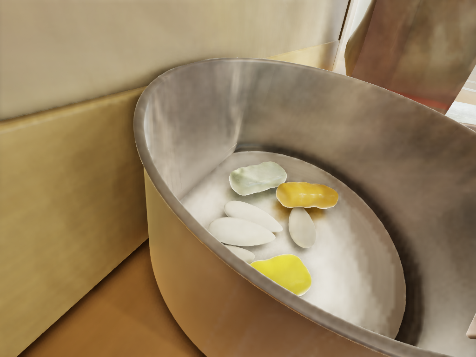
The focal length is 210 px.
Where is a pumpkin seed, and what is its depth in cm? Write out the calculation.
Position in the image: (241, 235)
Endpoints: (208, 227), (275, 238)
Size in the image = sqrt((275 - 208)^2 + (238 - 227)^2) = 68 px
True size: about 2.1 cm
Depth = focal length * true size / size in the image = 210 * 2.1 / 68 = 6.5 cm
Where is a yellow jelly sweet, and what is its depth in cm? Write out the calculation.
Position in the image: (307, 195)
Endpoints: (276, 194), (338, 195)
Size in the image = sqrt((338 - 276)^2 + (195 - 194)^2) = 62 px
True size: about 2.2 cm
Depth = focal length * true size / size in the image = 210 * 2.2 / 62 = 7.5 cm
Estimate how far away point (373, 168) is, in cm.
8.6
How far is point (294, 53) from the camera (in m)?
0.139
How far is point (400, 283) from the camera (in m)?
0.065
